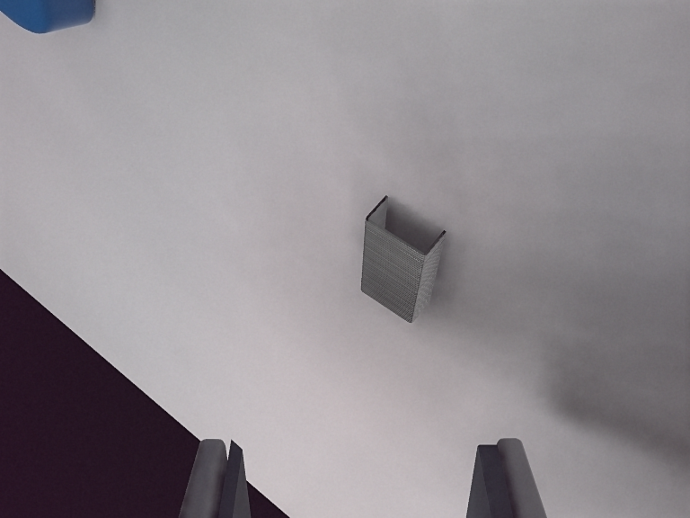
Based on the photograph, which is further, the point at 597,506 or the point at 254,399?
the point at 254,399

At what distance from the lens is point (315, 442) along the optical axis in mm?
270

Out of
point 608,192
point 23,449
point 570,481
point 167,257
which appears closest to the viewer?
point 608,192

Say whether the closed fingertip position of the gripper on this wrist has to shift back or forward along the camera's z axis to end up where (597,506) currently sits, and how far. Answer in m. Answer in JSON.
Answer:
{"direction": "forward", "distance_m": 0.036}

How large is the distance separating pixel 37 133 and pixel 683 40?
0.639 ft

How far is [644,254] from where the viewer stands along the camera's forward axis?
0.092 m

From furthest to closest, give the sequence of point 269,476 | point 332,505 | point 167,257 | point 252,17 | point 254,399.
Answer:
1. point 269,476
2. point 332,505
3. point 254,399
4. point 167,257
5. point 252,17

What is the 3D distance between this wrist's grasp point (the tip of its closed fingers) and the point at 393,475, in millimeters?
122

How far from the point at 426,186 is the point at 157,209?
107mm

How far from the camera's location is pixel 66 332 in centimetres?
125.7

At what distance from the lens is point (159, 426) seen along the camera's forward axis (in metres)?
1.215

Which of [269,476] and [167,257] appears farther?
[269,476]

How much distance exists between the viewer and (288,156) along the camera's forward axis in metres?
0.132

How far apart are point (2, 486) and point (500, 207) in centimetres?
122.3

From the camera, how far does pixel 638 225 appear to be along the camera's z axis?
0.089m

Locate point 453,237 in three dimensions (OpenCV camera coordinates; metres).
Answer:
(0.018, -0.003, 0.117)

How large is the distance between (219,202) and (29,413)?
1.164 m

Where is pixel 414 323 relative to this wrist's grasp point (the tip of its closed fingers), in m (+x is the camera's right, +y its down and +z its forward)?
(0.012, -0.024, 0.029)

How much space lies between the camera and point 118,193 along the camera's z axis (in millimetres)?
209

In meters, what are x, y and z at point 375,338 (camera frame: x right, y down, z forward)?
(0.007, 0.018, 0.166)

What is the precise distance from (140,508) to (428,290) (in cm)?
116.0

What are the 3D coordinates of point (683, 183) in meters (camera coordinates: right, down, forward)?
(0.038, -0.008, 0.081)

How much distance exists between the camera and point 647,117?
0.077 meters

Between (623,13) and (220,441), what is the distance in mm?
81

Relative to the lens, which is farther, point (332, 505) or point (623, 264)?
point (332, 505)

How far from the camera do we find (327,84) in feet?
0.358

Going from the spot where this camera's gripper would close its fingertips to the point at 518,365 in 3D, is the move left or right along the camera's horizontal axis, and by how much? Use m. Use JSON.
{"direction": "right", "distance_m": 0.029}
